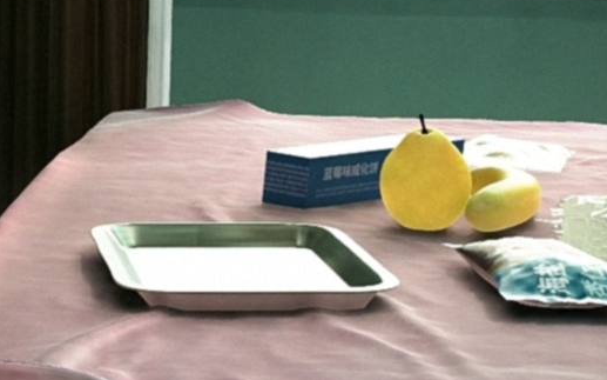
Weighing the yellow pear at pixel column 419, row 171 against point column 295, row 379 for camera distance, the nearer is point column 295, row 379.
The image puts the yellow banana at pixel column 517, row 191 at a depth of 1.76 meters.
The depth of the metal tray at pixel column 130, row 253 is 1.59 meters.
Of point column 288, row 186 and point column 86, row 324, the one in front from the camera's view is point column 86, row 324.
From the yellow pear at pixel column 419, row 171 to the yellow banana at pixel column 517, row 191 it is 0.09 meters.
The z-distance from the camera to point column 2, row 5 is 2.43 meters.
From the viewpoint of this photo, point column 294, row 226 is 1.64 meters away.
